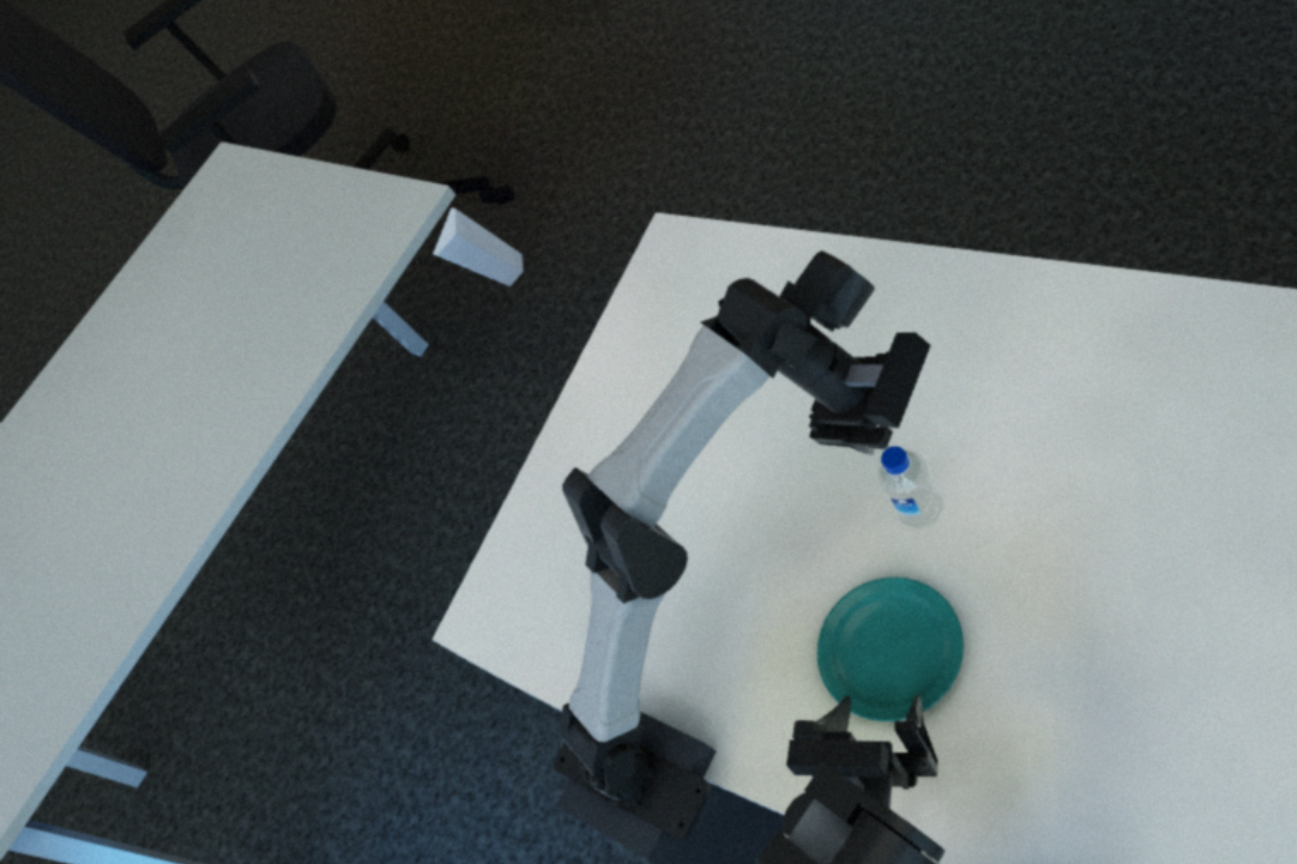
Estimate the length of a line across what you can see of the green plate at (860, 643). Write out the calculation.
Actual size ≈ 16.9 cm
Edge pixels: (840, 599), (940, 699)
Size in the image = √((940 - 840)² + (699 - 599)²) = 141 px
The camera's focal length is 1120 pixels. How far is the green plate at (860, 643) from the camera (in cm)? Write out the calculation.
Depth = focal length · actual size / size in the image = 1120 · 16.9 / 141 = 134.2 cm
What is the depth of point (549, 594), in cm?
152.5
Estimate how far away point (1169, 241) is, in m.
2.304
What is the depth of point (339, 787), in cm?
239.3
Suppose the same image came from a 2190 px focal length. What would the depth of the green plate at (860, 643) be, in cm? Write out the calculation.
Depth = focal length · actual size / size in the image = 2190 · 16.9 / 141 = 262.5 cm
